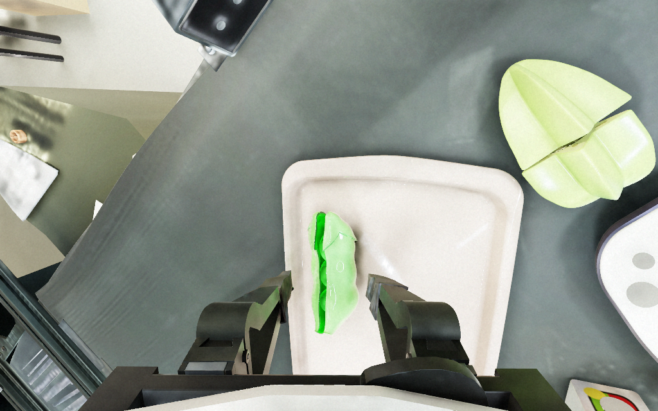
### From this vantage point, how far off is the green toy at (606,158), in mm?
139 millimeters

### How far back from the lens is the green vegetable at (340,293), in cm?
21.9 centimeters

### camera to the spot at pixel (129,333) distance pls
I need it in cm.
35.2 centimeters

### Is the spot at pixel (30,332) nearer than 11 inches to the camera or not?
no

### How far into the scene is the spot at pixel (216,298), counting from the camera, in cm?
29.5 centimeters

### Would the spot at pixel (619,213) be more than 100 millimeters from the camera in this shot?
yes

